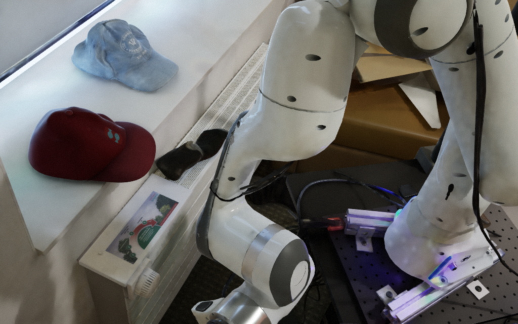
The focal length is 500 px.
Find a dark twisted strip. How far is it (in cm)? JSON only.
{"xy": [185, 157], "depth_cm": 128.9}
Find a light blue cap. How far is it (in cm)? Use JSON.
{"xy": [111, 49], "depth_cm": 126.4}
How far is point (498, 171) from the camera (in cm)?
67.7
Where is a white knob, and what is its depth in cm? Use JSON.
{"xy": [149, 284], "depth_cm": 112.5}
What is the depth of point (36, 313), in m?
1.054
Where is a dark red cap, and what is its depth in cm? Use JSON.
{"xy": [65, 149], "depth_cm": 102.1}
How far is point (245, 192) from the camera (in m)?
0.728
